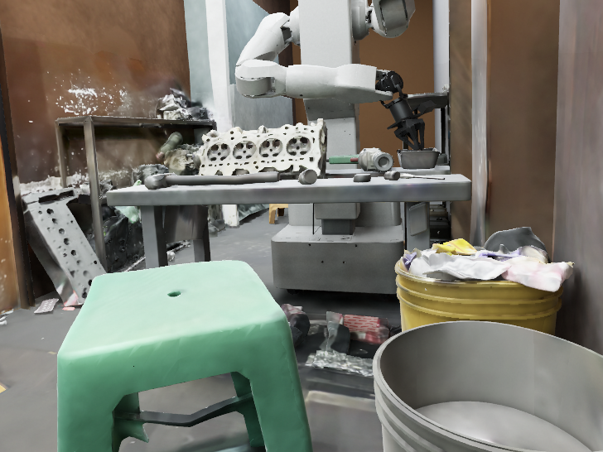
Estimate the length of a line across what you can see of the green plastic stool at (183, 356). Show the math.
Physical size ≈ 28.4 cm
Opposite edges: (57, 356), (295, 356)
Size in the image = 295 - 57 = 238 px
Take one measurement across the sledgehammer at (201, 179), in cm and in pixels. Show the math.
Physical size ≈ 35.4 cm
Opposite edges: (144, 182), (279, 175)
Size in the image = √((279 - 144)² + (182 - 175)²) = 135 px
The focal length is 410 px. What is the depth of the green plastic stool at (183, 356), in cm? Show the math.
Distance = focal length × physical size / size in the image = 410 × 28.4 / 238 = 48.9 cm
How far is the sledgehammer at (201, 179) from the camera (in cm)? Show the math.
Distance = focal length × physical size / size in the image = 410 × 35.4 / 135 = 107.5 cm
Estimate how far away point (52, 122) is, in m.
1.880
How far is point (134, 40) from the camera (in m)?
2.434
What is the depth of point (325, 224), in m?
1.631
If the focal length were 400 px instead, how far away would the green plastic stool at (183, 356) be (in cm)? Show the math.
Distance = focal length × physical size / size in the image = 400 × 28.4 / 238 = 47.7 cm
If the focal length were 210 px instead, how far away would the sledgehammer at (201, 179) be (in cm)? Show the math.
Distance = focal length × physical size / size in the image = 210 × 35.4 / 135 = 55.1 cm
